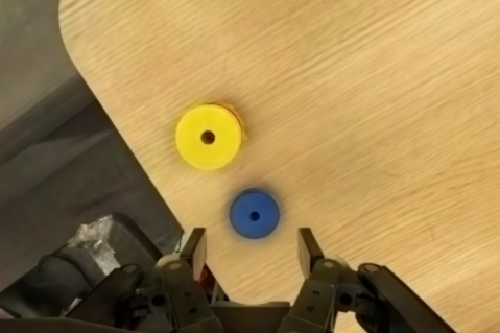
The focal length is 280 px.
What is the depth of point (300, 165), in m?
0.210
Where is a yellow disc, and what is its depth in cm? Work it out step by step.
Position in the image: (193, 139)
Edges: (175, 137), (241, 137)
Apparent size = 241 − 175 = 66 px
Actual size ≈ 3.6 cm
Distance = focal length × actual size / apparent size = 280 × 3.6 / 66 = 15.3 cm
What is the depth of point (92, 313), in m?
0.102
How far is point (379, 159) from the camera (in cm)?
21.0
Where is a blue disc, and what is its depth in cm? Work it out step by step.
Position in the image: (241, 206)
Edges: (229, 213), (279, 213)
Apparent size = 279 − 229 = 50 px
Actual size ≈ 3.6 cm
Distance = focal length × actual size / apparent size = 280 × 3.6 / 50 = 20.2 cm
